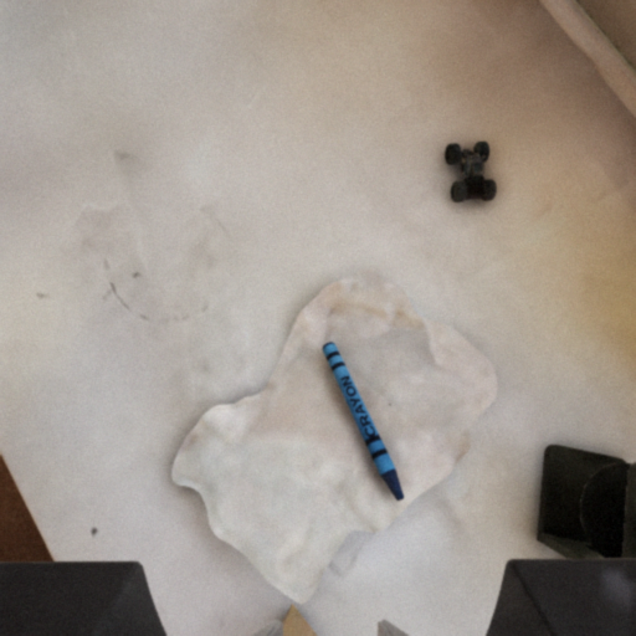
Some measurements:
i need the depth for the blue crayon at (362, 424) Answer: Looks like 21.0 centimetres.
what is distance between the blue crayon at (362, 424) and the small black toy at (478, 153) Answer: ~18.5 centimetres
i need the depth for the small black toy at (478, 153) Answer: Somewhere near 27.3 centimetres.
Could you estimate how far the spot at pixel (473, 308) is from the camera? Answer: Maybe 26.6 centimetres.
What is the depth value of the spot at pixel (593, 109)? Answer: I'd estimate 29.4 centimetres.
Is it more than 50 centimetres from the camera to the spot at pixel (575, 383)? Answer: nope
